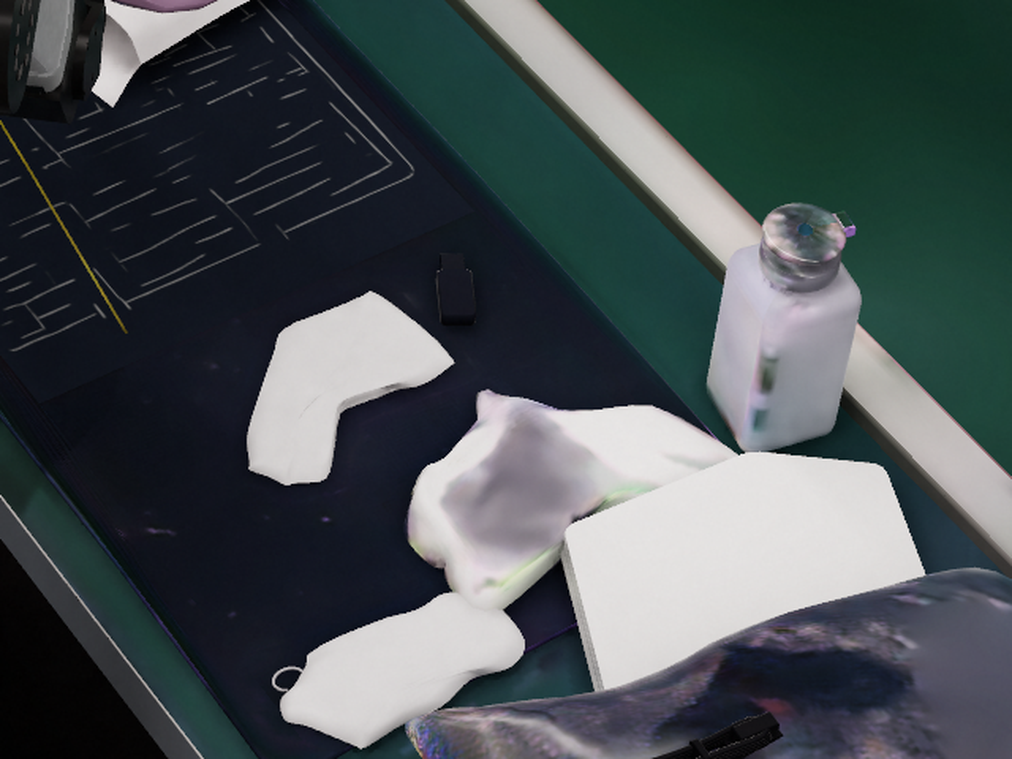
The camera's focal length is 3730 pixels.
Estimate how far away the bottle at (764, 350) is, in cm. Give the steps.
True size ~ 6.7 cm
Endpoints: (714, 339), (847, 368)
Apparent size = sqrt((847 - 714)**2 + (368 - 339)**2) = 136 px
Depth = focal length * true size / apparent size = 3730 * 6.7 / 136 = 183.8 cm
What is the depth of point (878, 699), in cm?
162.9
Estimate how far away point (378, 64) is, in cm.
202.4
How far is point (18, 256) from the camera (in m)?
1.900
